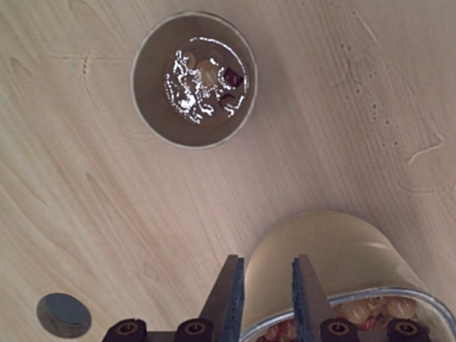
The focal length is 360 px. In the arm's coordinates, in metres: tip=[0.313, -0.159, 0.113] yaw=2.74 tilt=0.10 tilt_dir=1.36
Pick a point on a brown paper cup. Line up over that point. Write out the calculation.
Brown paper cup: at (157, 77)
Where the gripper would land: (265, 187)
Offset right in the image ≈ -0.069 m
Offset up in the image ≈ 0.090 m
Image right, in the arm's axes = (cos(yaw), sin(yaw)) = (cos(2.74), sin(2.74)) = (-0.920, 0.391)
Image up, in the arm's axes = (-sin(yaw), cos(yaw)) = (-0.391, -0.920)
Move = offset right · image right + offset up · image up = -0.069 · (-0.920, 0.391) + 0.090 · (-0.391, -0.920) = (0.028, -0.110) m
Target = tip + move = (0.313, -0.159) + (0.028, -0.110) = (0.341, -0.269) m
Distance to move = √(0.028² + (-0.110)²) = 0.114 m
Already lined up (within 0.02 m)? 0.114 ≥ 0.02, so no
